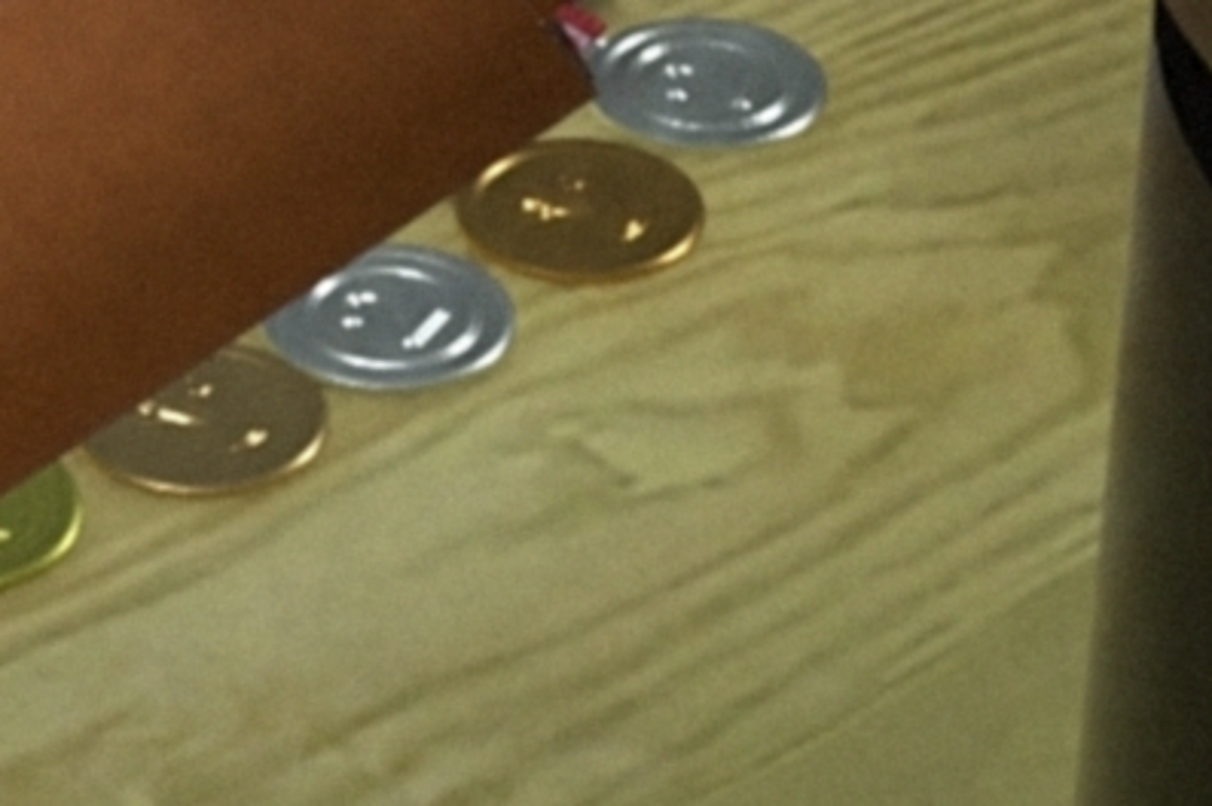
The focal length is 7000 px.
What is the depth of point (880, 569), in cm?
97.9
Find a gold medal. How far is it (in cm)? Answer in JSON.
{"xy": [541, 224], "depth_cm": 104.6}
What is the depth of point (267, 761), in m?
0.941
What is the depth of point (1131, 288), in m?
0.636
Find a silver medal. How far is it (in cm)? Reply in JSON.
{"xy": [694, 102], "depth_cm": 107.4}
